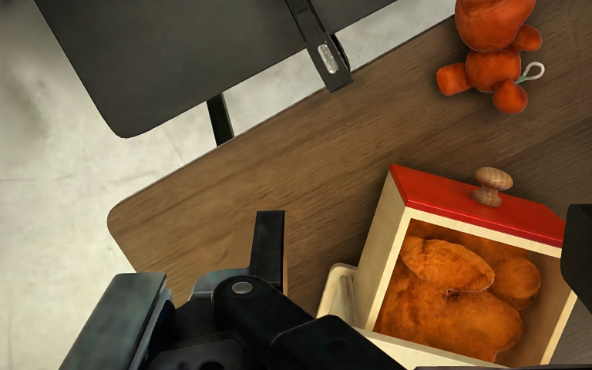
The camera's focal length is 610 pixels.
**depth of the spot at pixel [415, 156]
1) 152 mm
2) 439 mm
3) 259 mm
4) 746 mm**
2

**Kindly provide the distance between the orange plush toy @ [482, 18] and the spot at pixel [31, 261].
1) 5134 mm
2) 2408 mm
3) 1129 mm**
3

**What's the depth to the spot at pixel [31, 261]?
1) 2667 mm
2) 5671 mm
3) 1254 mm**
3

